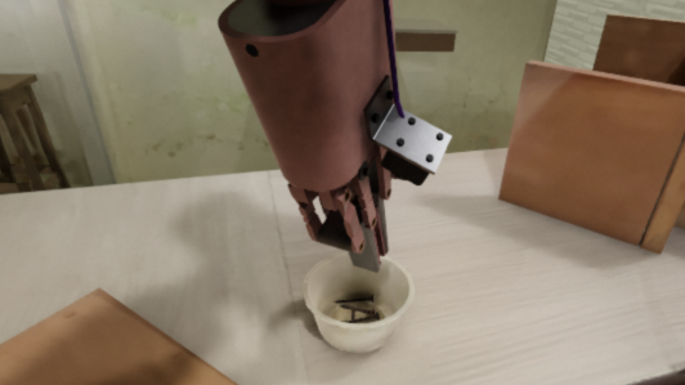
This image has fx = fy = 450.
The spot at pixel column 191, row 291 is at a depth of 0.433 meters.
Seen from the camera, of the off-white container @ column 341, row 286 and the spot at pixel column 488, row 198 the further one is the spot at pixel column 488, row 198.
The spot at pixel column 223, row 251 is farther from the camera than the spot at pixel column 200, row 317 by 0.080 meters.
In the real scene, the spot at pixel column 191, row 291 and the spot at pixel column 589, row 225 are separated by 0.438 meters, point to point.
